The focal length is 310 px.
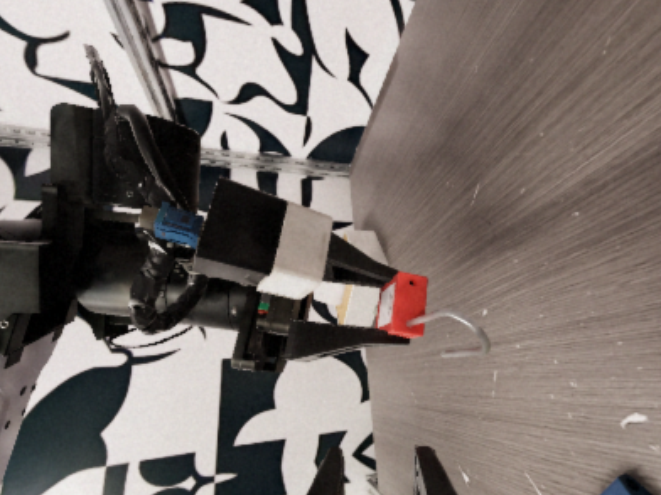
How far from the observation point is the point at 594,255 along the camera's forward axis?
0.179 metres

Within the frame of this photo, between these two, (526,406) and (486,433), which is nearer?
(526,406)

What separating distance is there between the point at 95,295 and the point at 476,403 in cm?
31.9

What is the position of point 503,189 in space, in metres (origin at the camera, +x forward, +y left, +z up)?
(0.263, -0.154, 0.051)

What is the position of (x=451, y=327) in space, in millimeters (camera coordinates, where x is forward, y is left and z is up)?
(333, -138, -91)

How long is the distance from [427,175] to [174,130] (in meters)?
0.293

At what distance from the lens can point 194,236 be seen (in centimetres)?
12.4

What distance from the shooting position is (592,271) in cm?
17.9

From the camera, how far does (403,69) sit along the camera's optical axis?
48.7 cm

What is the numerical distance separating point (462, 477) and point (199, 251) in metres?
0.359

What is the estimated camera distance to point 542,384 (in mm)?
210

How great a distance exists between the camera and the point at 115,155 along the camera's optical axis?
0.144m

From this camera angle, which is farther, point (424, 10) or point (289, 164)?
point (289, 164)

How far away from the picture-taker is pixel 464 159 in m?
0.322

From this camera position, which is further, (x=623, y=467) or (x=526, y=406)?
(x=526, y=406)

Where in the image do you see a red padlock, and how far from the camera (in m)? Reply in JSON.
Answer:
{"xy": [397, 312], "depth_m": 0.184}

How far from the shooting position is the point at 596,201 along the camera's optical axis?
180 mm

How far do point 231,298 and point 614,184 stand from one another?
0.238 m
